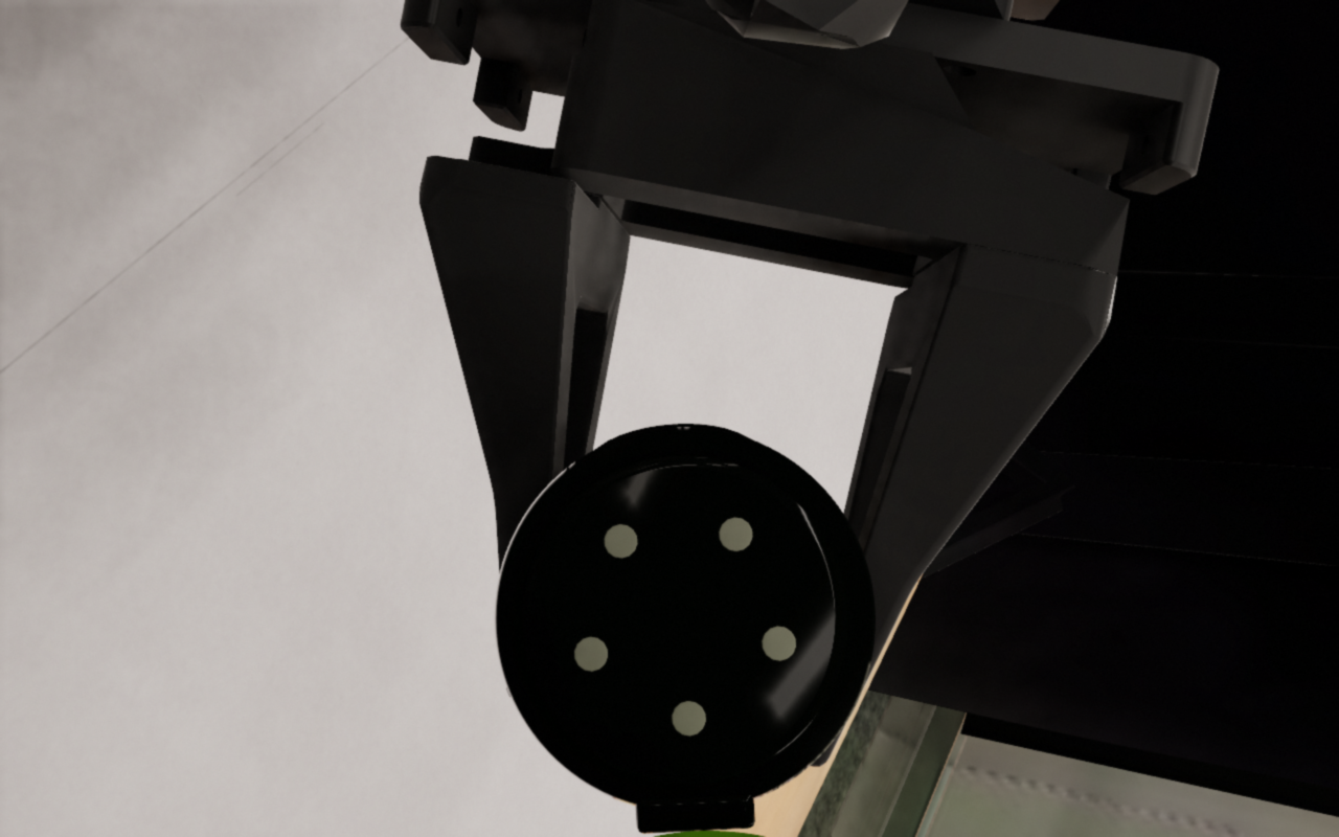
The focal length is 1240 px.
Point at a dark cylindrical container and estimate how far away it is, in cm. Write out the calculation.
Pixel: (683, 540)
Endpoints: (573, 775), (796, 464)
Span in pixels = sqrt((796 - 573)^2 + (775 - 464)^2) = 383 px
Actual span: about 3.9 cm
Depth = focal length * actual span / span in pixels = 1240 * 3.9 / 383 = 12.6 cm
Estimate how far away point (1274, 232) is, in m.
1.28
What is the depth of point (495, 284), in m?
0.16
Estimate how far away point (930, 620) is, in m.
1.54
